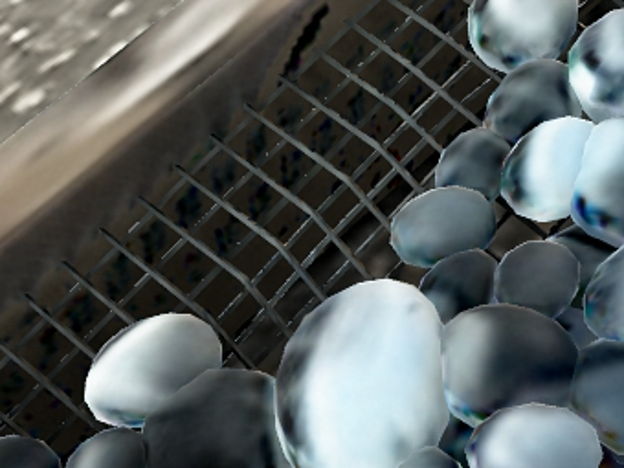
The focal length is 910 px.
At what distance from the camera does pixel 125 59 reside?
170mm

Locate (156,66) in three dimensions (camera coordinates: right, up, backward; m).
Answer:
(-0.026, 0.028, -0.166)

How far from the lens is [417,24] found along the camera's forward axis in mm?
186

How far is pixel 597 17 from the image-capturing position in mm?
225

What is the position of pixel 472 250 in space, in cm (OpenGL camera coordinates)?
(2.4, -0.2, -13.6)

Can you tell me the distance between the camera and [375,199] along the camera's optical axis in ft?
0.672

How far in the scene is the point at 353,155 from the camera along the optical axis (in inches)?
7.60

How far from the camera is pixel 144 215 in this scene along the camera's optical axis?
16.7 centimetres

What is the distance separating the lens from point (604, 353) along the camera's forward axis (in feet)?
0.384

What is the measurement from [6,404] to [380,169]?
0.292 feet

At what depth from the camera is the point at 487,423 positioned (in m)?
0.116

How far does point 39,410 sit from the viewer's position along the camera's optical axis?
0.174 m

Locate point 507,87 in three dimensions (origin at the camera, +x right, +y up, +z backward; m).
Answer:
(0.032, 0.023, -0.147)
